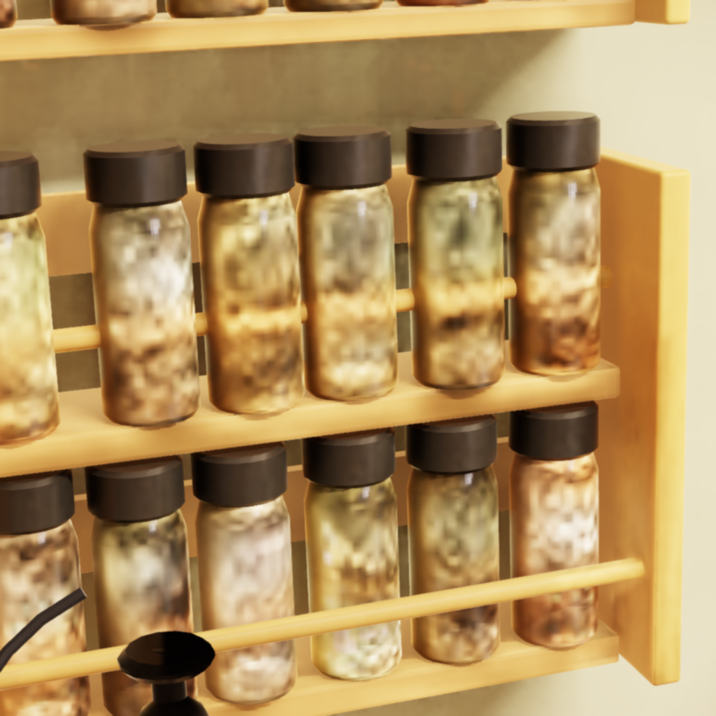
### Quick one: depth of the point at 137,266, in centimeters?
65.1

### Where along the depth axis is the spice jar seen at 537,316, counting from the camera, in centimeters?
71.5

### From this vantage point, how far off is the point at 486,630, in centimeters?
74.0

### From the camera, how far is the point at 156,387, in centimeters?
66.4

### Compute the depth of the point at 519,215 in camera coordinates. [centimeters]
71.0

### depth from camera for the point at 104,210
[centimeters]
65.3

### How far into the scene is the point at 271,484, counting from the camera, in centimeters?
69.0

